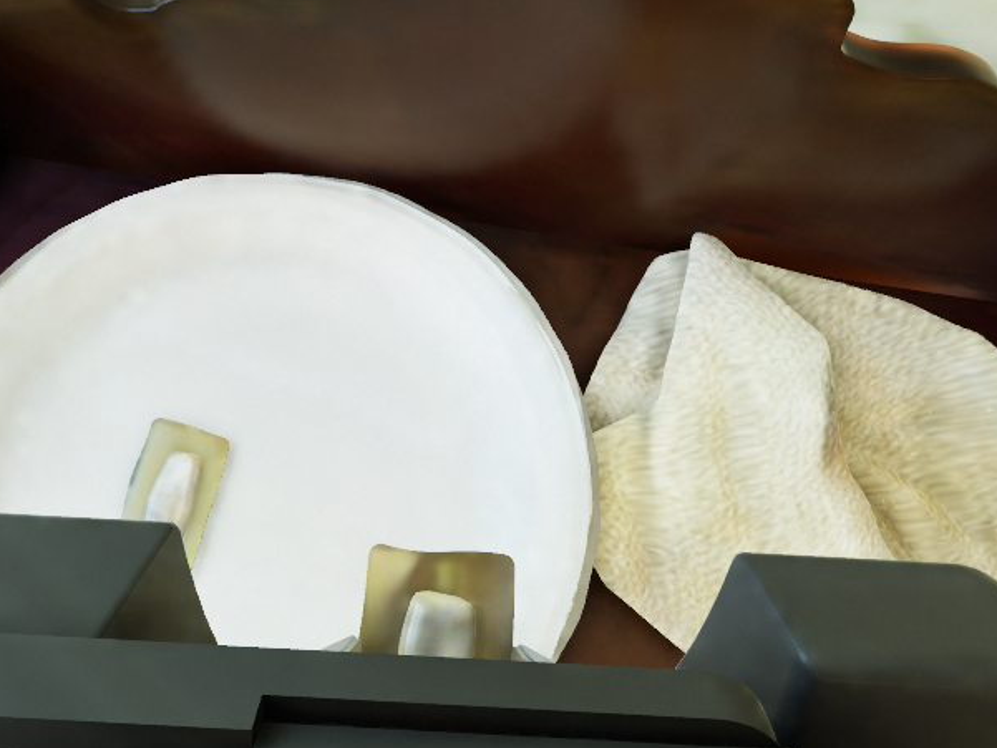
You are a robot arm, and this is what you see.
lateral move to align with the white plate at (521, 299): 1.2 inches to the right
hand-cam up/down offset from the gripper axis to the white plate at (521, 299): 1.0 inches up
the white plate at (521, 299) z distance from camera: 11.0 inches
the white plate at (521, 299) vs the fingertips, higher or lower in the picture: higher
